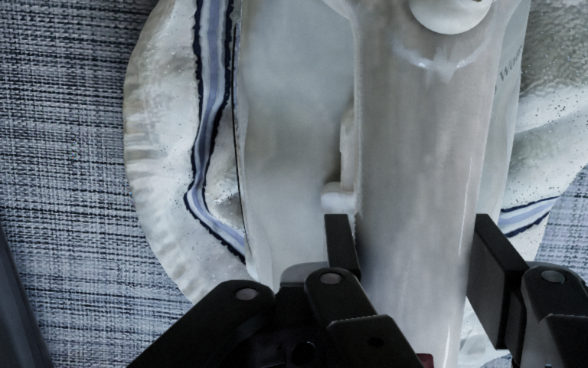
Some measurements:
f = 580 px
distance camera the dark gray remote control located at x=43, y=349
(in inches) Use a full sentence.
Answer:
The depth of the dark gray remote control located at x=43, y=349 is 12.2 inches.
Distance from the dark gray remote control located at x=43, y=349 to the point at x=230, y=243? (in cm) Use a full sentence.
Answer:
The real-world distance between the point at x=230, y=243 and the dark gray remote control located at x=43, y=349 is approximately 11.6 centimetres.
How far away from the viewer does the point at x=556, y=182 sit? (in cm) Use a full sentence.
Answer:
The range from the camera to the point at x=556, y=182 is 26.1 centimetres.
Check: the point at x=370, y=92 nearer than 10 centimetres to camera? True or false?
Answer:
False.
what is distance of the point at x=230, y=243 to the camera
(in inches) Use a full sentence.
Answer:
In this image, the depth of the point at x=230, y=243 is roughly 11.8 inches.
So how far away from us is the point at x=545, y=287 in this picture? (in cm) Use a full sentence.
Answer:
The camera sees the point at x=545, y=287 at a depth of 12.0 centimetres.
